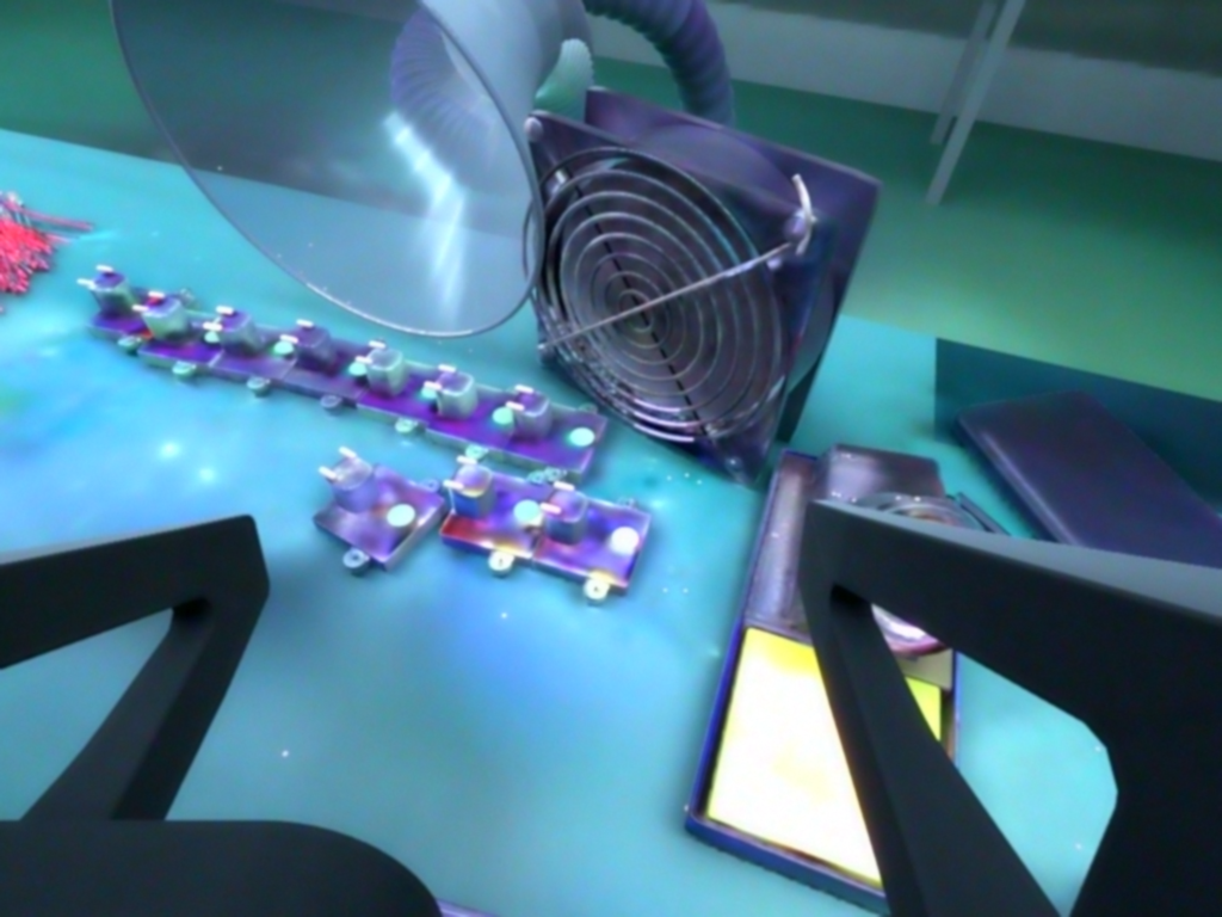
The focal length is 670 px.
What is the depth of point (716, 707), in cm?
20.5
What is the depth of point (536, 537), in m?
0.251
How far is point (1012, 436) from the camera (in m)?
0.296
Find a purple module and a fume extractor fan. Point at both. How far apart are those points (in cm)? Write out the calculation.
Purple module: at (574, 530), depth ~ 24.3 cm
Fume extractor fan: at (744, 307), depth ~ 24.1 cm
Gap in the image plane ~ 10.1 cm
Depth gap = 24.3 - 24.1 = 0.2 cm
Straight-line distance = sqrt(gap in the image plane**2 + depth gap**2) = sqrt(10.1**2 + 0.2**2) = 10.1 cm
